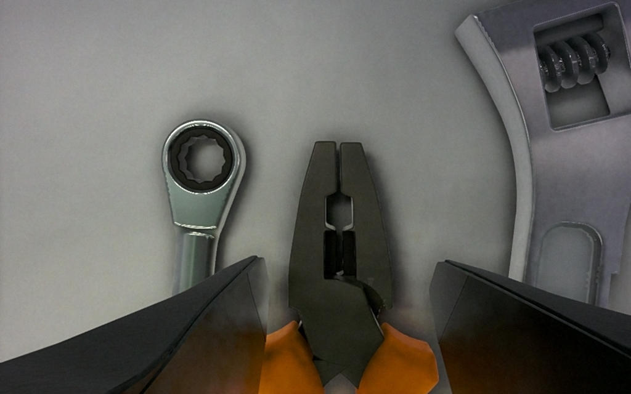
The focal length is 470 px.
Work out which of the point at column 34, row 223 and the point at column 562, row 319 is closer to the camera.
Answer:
the point at column 562, row 319
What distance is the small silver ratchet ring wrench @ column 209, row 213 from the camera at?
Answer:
around 11.6 cm
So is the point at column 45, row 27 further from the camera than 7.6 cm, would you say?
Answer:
yes
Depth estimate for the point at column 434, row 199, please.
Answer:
around 12.1 cm
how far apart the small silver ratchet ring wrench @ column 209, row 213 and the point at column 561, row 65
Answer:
around 9.0 cm
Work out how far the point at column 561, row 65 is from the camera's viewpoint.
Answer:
around 10.8 cm
